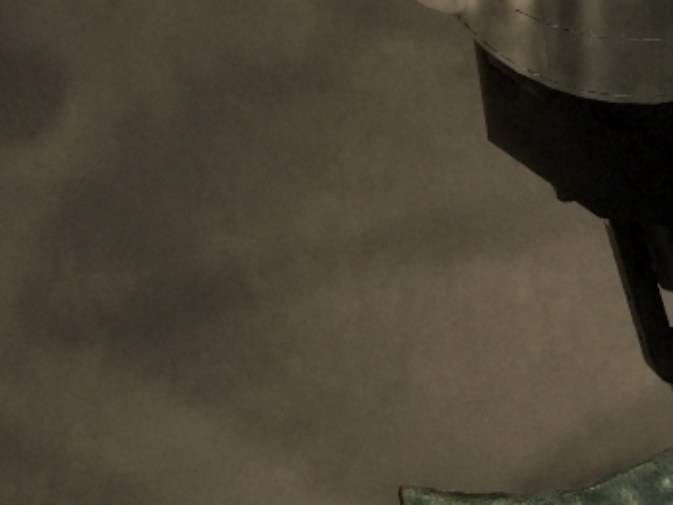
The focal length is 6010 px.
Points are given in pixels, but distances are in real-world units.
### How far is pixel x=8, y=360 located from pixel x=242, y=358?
0.06 meters.

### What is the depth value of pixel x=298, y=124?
1.46 meters.

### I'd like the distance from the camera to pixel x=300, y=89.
1.47 meters.

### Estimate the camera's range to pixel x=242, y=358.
1.43 meters.

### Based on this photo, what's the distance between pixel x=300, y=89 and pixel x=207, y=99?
0.02 meters.

